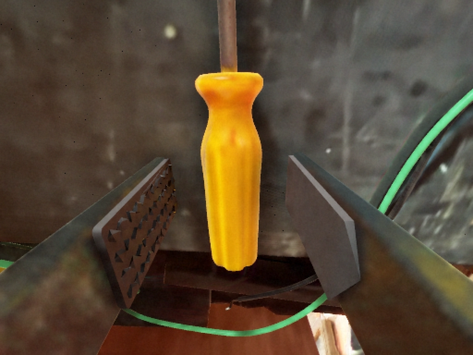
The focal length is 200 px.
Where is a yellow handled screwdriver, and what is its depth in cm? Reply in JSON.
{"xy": [224, 172], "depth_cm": 7.5}
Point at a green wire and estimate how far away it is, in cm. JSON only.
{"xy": [451, 114], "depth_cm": 8.4}
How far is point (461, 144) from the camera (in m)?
0.096
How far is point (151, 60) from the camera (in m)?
0.083
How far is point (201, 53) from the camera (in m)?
0.082
